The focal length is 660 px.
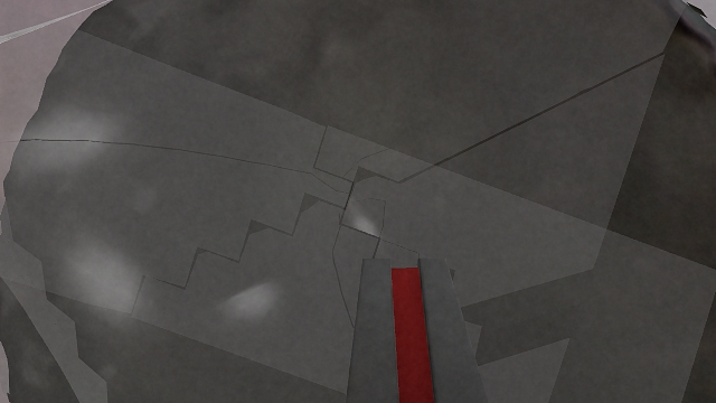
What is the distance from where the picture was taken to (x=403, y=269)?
0.110m

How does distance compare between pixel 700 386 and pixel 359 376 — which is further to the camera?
pixel 700 386

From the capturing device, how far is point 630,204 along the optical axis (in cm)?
16.5

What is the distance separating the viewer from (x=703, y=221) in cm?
16.6

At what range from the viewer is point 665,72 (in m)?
0.166

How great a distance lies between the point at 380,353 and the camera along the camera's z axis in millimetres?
93

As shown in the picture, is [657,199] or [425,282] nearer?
[425,282]

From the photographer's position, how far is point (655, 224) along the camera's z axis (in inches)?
6.51

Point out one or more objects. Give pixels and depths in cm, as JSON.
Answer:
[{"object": "black round disc", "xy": [665, 172], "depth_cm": 16.5}]

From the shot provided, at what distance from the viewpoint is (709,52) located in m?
0.166

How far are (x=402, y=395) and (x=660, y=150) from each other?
0.366 feet

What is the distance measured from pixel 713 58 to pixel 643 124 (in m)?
0.024

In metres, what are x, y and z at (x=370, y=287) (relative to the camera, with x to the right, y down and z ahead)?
(0.002, 0.014, 0.105)

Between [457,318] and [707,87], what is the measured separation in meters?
0.109

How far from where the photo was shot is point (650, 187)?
165 millimetres

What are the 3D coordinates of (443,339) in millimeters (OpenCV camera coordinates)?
(12, 20, 95)

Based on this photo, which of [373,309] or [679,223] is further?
[679,223]
